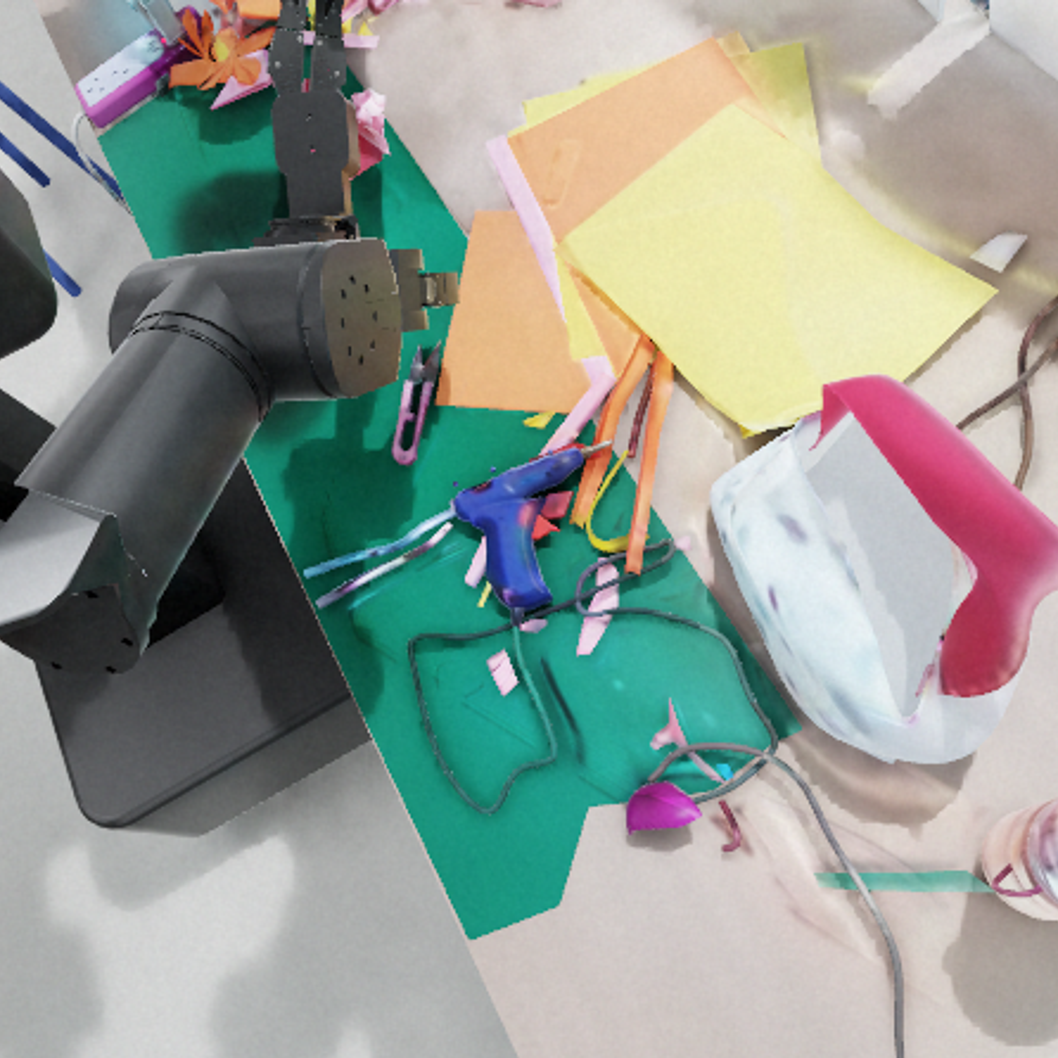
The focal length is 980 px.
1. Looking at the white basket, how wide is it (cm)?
Approximately 24.0 centimeters.
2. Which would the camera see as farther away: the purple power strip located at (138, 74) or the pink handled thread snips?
The purple power strip.
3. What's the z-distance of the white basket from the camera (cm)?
Approximately 69.6 centimeters.
